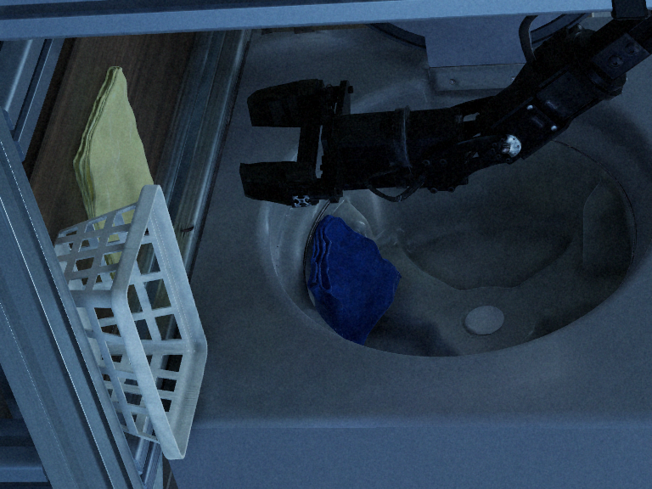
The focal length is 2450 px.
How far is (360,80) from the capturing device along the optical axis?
174.5 cm

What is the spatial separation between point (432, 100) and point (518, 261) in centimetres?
13.1

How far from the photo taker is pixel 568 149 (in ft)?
5.618

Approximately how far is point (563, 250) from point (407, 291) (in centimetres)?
11.8

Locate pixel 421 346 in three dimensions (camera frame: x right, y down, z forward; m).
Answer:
(0.067, 0.072, 1.722)

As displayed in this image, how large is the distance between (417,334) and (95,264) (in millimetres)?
338

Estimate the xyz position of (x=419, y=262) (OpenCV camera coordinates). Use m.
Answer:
(0.068, 0.013, 1.781)

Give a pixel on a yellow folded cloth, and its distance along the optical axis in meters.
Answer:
(99,162), 1.548 meters

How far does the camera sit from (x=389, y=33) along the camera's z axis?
172.7 centimetres

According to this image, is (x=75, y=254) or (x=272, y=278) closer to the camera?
(x=75, y=254)

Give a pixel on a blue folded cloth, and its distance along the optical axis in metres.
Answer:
(362, 287), 1.704 metres

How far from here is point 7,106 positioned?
132.1 centimetres

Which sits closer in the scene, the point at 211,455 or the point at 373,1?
the point at 373,1

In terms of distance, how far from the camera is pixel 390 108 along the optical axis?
1738mm

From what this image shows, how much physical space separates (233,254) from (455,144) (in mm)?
190

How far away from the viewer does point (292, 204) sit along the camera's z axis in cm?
155.5

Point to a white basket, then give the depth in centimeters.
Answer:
(143, 217), 146.5 centimeters

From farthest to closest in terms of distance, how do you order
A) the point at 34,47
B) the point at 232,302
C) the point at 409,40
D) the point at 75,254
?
the point at 409,40
the point at 232,302
the point at 75,254
the point at 34,47

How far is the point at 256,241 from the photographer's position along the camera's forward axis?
5.406 feet

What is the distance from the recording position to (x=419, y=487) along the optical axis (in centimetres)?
155.5
